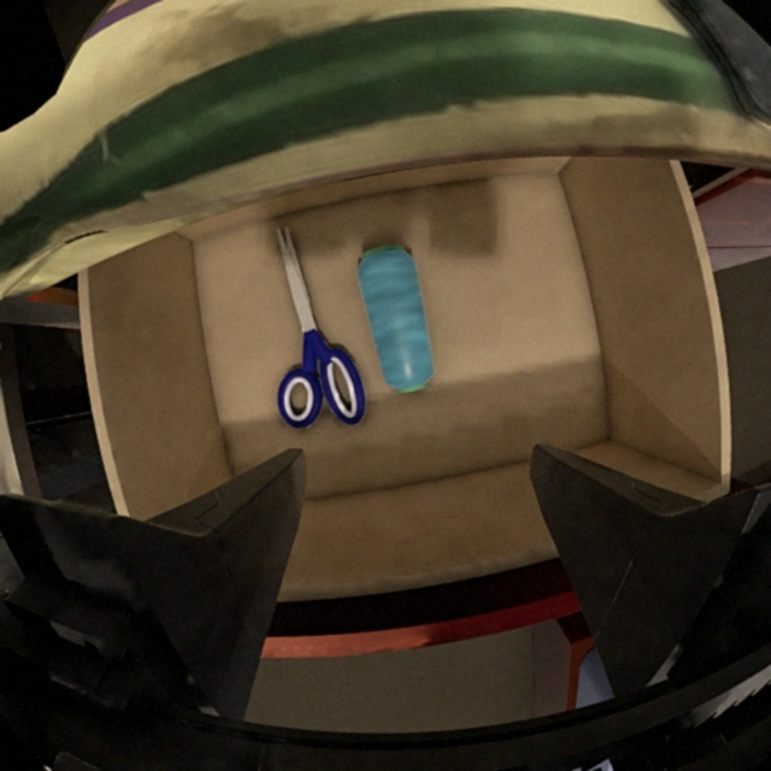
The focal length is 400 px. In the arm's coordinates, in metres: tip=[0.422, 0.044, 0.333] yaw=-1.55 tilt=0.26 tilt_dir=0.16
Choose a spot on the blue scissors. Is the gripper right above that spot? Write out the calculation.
Blue scissors: pixel (311, 348)
Where the gripper would land: (406, 394)
Offset right in the picture ≈ -0.084 m
Offset up in the picture ≈ 0.043 m
Picture right, in the arm's axes = (cos(yaw), sin(yaw)) = (cos(-1.55), sin(-1.55)) = (0.021, -1.000)
Picture up, in the arm's axes = (-sin(yaw), cos(yaw)) = (1.000, 0.021)
Move = offset right * picture right + offset up * picture up = -0.084 * (0.021, -1.000) + 0.043 * (1.000, 0.021) = (0.041, 0.085) m
New position = tip + move = (0.422, 0.044) + (0.041, 0.085) = (0.463, 0.129) m
Length of the move = sqrt(0.041^2 + 0.085^2) = 0.094 m
Lined up (within 0.02 m)? 0.094 >= 0.02, so no
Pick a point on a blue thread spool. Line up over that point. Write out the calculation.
Blue thread spool: pixel (394, 276)
Where the gripper would land: (406, 394)
Offset right in the picture ≈ -0.009 m
Offset up in the picture ≈ 0.097 m
Picture right, in the arm's axes = (cos(yaw), sin(yaw)) = (cos(-1.55), sin(-1.55)) = (0.021, -1.000)
Picture up, in the arm's axes = (-sin(yaw), cos(yaw)) = (1.000, 0.021)
Move = offset right * picture right + offset up * picture up = -0.009 * (0.021, -1.000) + 0.097 * (1.000, 0.021) = (0.097, 0.011) m
New position = tip + move = (0.422, 0.044) + (0.097, 0.011) = (0.519, 0.055) m
Length of the move = sqrt(0.097^2 + 0.011^2) = 0.098 m
Lined up to begin with (within 0.02 m)? 0.098 >= 0.02, so no
